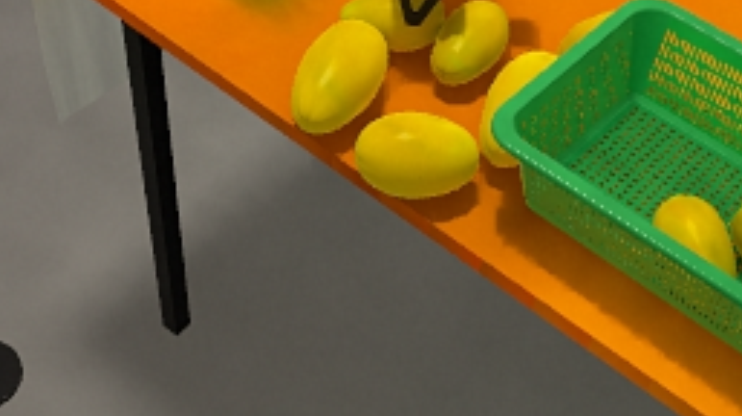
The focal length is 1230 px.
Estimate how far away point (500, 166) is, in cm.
113.8
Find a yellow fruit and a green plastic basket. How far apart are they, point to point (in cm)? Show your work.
Yellow fruit: pixel (339, 76), depth: about 114.1 cm
Green plastic basket: pixel (642, 36), depth: about 119.7 cm
Offset across the image: about 29.5 cm
Depth offset = 119.7 - 114.1 = 5.6 cm
Total distance = sqrt(offset across the image^2 + depth offset^2) = sqrt(29.5^2 + 5.6^2) = 30.0 cm
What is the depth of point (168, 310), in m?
1.844
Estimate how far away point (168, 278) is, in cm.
177.5
